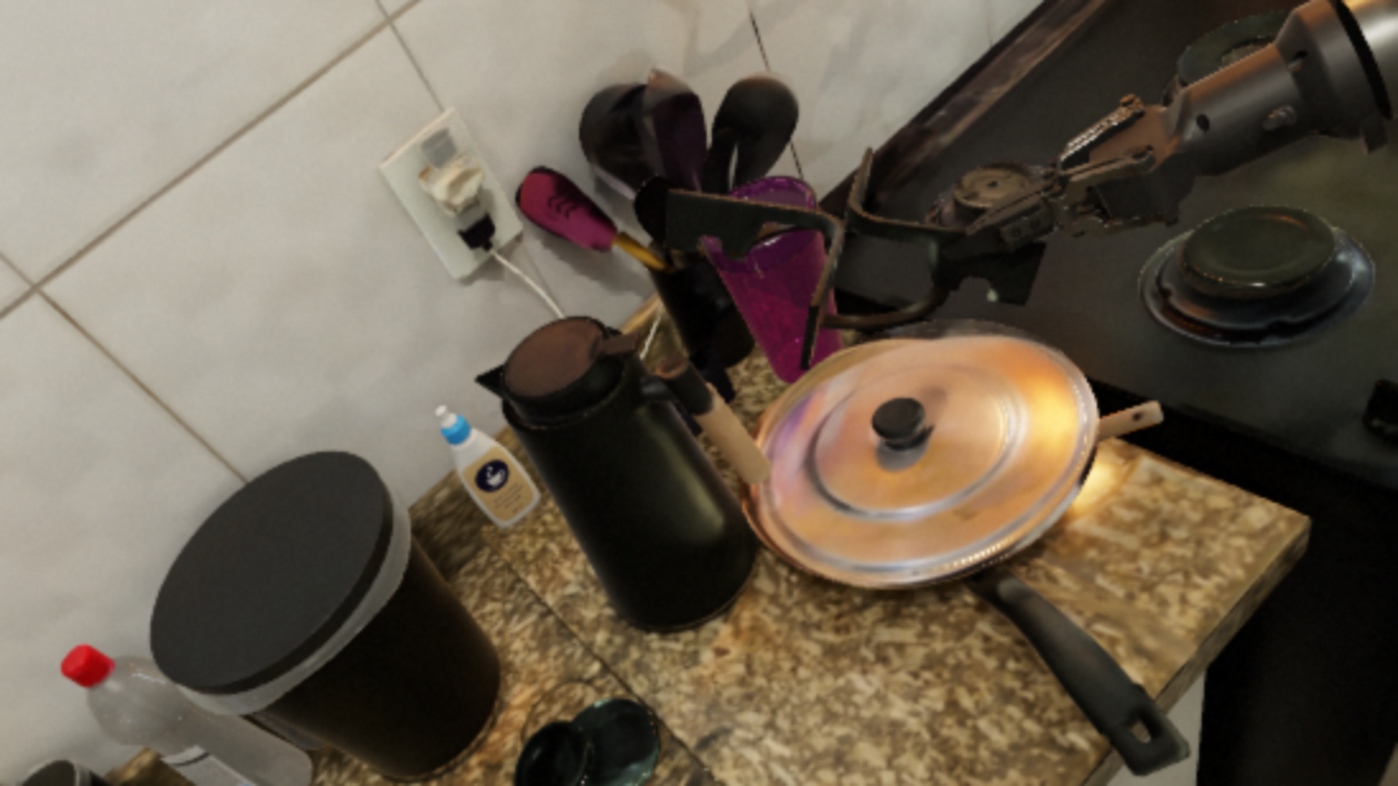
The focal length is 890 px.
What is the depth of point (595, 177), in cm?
86.0
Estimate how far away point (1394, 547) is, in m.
0.626
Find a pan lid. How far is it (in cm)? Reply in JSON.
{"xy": [952, 404], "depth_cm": 69.7}
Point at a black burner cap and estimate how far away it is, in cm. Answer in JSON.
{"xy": [1289, 233], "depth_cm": 72.0}
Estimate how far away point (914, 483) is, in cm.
66.9
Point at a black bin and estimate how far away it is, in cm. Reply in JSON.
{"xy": [248, 560], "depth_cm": 68.4}
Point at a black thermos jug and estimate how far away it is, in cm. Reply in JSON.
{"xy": [610, 481], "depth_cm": 63.2}
